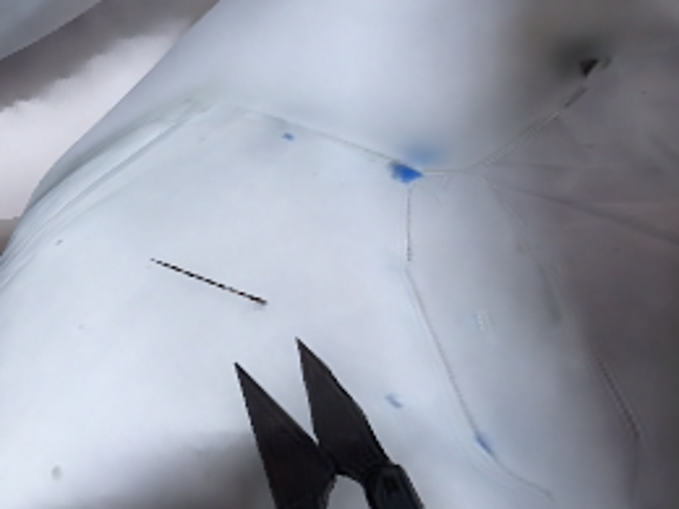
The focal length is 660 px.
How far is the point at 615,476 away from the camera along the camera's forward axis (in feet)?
0.476

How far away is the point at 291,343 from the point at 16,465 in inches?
2.93

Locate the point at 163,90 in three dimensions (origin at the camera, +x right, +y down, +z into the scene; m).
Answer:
(-0.090, -0.084, 0.344)

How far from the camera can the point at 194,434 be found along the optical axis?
158mm

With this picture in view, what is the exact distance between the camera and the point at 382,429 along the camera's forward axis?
0.511 ft

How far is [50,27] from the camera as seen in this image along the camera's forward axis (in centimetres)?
43.5

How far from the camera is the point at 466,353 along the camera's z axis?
0.171m

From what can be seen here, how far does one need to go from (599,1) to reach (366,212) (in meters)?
0.138

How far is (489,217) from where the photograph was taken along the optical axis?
0.691 feet

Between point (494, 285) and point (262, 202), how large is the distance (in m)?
0.085

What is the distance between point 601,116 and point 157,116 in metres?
0.192

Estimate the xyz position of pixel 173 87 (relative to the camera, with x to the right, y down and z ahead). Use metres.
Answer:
(-0.083, -0.083, 0.337)

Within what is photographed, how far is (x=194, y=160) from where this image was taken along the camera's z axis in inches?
10.10

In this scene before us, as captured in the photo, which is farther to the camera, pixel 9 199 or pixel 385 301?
pixel 9 199

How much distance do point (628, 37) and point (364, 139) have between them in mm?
111

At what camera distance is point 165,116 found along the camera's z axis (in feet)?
0.997

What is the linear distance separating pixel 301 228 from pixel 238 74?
0.412ft

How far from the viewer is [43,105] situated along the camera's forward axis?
453 millimetres

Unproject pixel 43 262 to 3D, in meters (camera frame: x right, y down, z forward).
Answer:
(-0.099, 0.003, 0.223)
